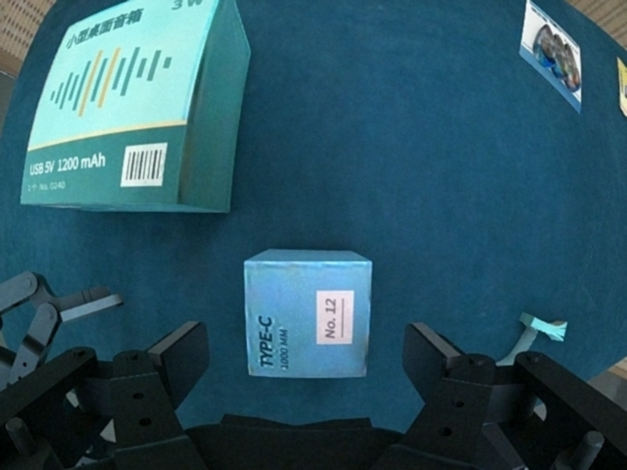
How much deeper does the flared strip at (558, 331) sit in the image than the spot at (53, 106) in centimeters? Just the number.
8.9
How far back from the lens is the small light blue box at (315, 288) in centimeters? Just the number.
14.3
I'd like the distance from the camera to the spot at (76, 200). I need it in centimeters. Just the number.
12.4
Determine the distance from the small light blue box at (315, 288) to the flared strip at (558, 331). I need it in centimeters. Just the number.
30.2
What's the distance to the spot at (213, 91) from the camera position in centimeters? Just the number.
15.1
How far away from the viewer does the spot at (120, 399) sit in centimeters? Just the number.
3.6
